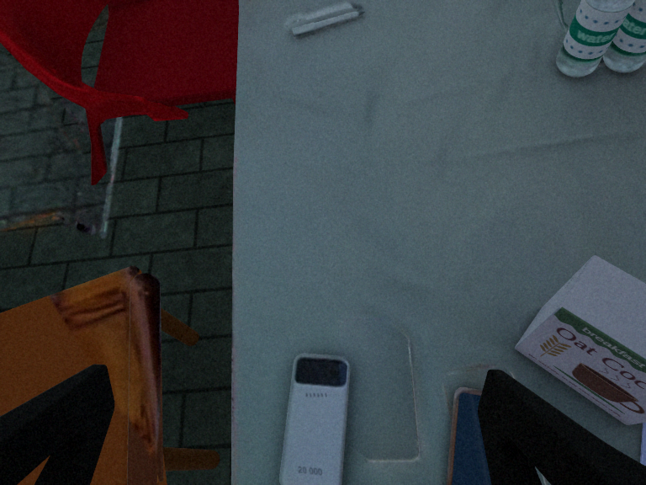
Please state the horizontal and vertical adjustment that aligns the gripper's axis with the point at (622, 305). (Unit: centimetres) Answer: right 27.4 / down 16.2
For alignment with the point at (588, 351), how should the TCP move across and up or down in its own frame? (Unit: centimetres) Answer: right 26.2 / down 22.1
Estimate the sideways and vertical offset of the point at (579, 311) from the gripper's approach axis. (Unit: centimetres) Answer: right 23.6 / down 16.8
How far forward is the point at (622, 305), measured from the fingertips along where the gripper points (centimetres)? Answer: 26.5
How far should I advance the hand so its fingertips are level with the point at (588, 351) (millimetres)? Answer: 271
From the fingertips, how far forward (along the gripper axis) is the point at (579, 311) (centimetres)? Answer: 26.3
